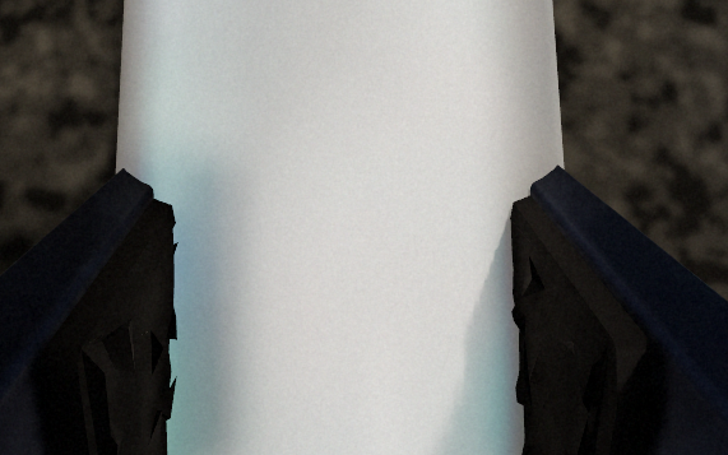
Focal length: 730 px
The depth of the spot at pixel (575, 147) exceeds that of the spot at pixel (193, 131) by 7.1 cm.
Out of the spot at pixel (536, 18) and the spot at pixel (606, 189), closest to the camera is the spot at pixel (536, 18).
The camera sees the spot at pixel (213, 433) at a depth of 5.5 cm.
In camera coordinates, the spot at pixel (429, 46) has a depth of 6.0 cm.
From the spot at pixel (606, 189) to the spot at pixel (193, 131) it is 9.0 cm.
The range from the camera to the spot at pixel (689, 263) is 12.8 cm.
